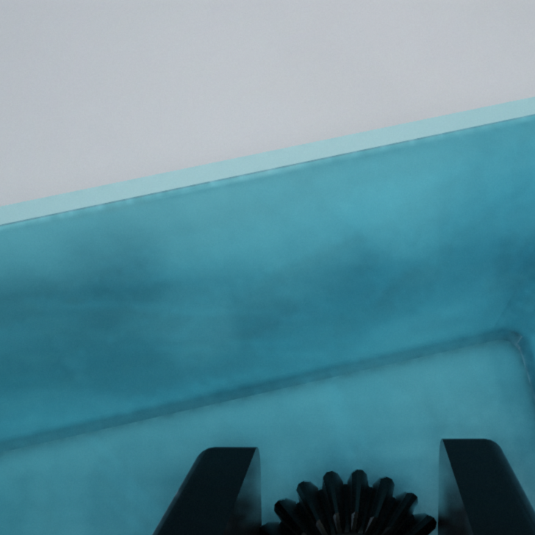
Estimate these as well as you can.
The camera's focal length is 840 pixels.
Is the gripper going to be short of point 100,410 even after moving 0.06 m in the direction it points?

no

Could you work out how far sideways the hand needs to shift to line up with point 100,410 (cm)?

left by 3.7 cm

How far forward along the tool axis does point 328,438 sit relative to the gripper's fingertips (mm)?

38 mm

